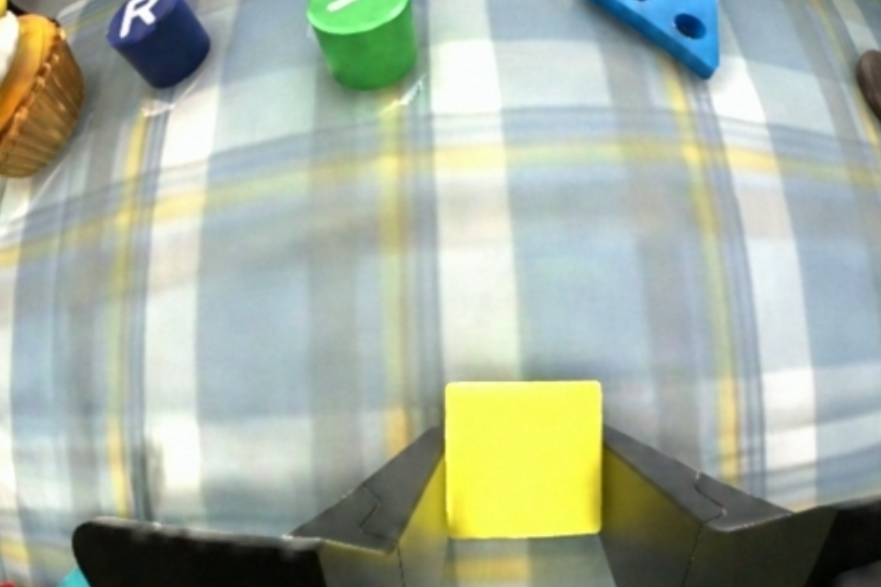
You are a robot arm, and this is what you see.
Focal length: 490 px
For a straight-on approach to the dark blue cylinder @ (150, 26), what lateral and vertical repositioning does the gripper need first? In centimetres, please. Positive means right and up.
[-10.5, +11.7]

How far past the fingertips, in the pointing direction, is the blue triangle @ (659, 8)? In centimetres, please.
5.8

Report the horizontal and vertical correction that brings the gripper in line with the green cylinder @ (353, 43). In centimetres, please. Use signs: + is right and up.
[-3.9, +9.7]

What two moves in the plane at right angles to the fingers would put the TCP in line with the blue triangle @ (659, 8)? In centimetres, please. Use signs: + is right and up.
[+5.3, +12.1]

